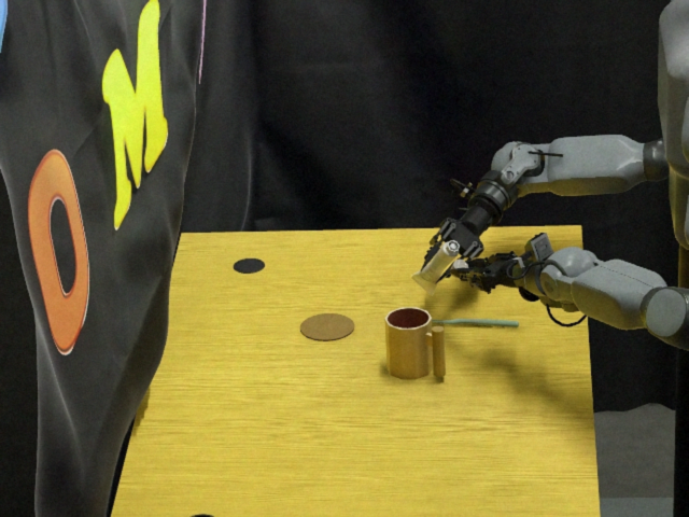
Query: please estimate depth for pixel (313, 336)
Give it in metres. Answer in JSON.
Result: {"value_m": 4.57}
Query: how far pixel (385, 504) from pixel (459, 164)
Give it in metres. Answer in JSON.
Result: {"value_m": 1.45}
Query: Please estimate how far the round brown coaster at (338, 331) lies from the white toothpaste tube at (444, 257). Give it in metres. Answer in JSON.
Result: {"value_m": 0.25}
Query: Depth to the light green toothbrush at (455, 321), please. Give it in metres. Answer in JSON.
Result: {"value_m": 4.58}
